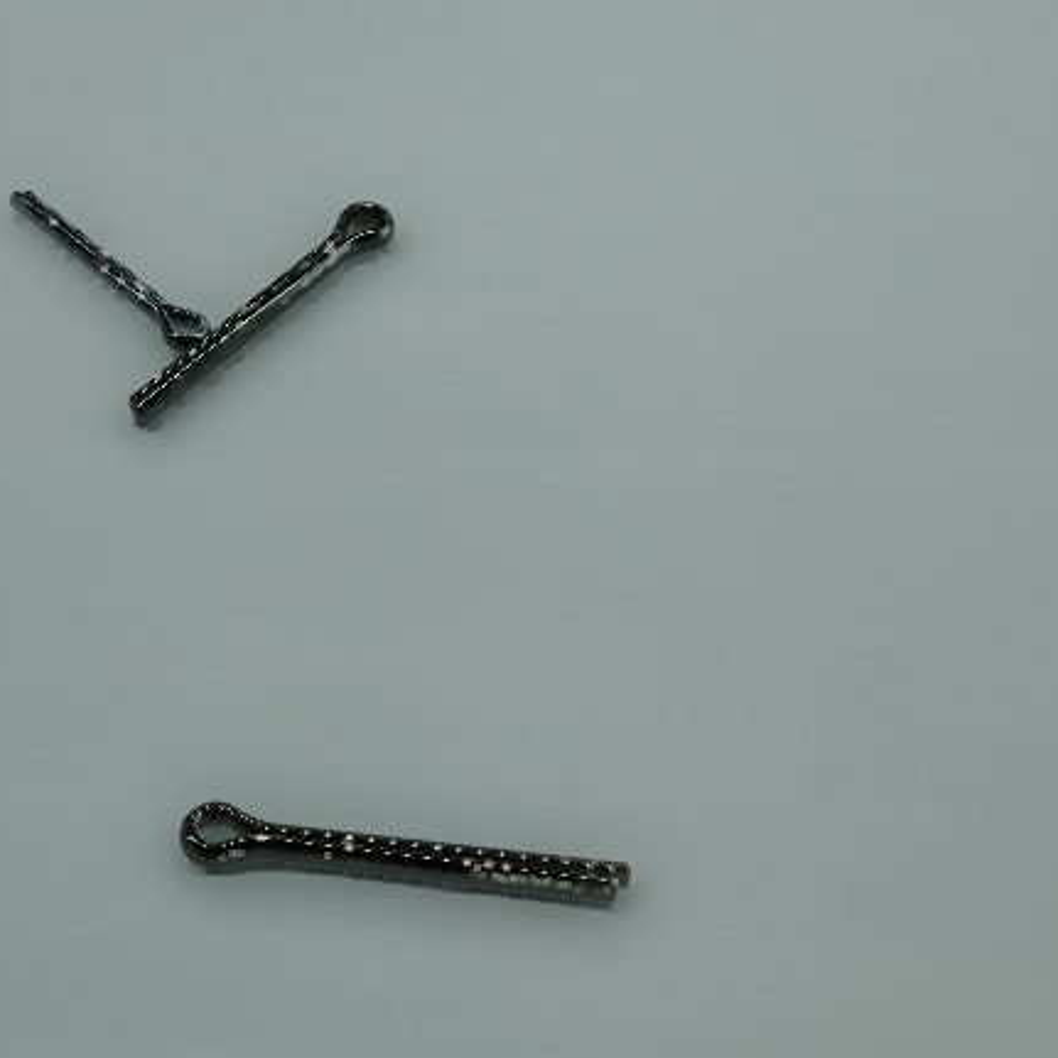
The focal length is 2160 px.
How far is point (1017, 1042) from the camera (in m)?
0.249
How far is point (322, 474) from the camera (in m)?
0.297
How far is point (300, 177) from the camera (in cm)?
33.2
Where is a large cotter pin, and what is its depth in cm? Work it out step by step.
Location: (371, 848)
Endpoints: (179, 831), (630, 870)
Size in the image = √((630 - 179)² + (870 - 831)²) = 453 px
Actual size ≈ 5.4 cm
Distance = focal length × actual size / size in the image = 2160 × 5.4 / 453 = 25.7 cm
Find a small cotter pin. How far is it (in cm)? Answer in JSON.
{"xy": [158, 310], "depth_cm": 31.0}
